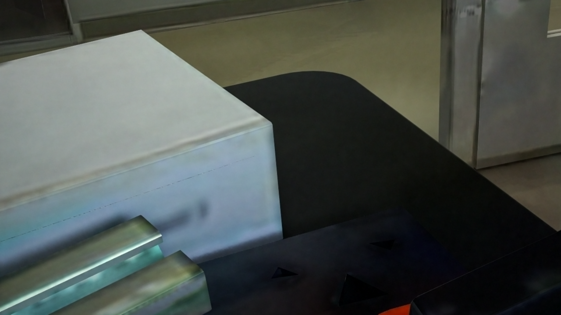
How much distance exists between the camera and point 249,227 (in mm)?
170

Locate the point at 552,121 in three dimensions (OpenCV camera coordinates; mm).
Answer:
(698, -92, 1644)

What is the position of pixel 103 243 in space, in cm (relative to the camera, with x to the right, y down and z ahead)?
(-3.3, 1.6, 12.0)

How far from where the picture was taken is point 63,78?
0.200 m

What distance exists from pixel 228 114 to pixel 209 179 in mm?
19

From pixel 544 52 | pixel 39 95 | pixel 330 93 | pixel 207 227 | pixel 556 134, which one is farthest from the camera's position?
pixel 556 134

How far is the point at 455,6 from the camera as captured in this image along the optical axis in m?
1.450

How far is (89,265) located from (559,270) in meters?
0.080

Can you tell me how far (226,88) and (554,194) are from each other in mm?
1437

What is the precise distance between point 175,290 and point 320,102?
0.532 feet

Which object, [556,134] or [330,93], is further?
[556,134]

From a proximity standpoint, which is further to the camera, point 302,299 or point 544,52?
point 544,52

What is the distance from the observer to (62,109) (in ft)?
0.586

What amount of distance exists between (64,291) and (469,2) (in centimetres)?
145.8

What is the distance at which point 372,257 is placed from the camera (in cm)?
14.9

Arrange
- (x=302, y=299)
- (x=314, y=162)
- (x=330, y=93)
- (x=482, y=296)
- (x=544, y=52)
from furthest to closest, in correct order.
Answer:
(x=544, y=52) > (x=330, y=93) > (x=314, y=162) > (x=302, y=299) > (x=482, y=296)

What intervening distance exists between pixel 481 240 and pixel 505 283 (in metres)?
0.069

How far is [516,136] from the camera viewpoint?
1641 mm

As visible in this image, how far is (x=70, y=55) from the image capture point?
0.720 ft

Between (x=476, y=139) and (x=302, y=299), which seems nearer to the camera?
(x=302, y=299)

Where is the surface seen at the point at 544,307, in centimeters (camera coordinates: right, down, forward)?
(4.2, 2.4, 10.1)

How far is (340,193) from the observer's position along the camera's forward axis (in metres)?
0.198

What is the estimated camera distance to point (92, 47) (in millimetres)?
225
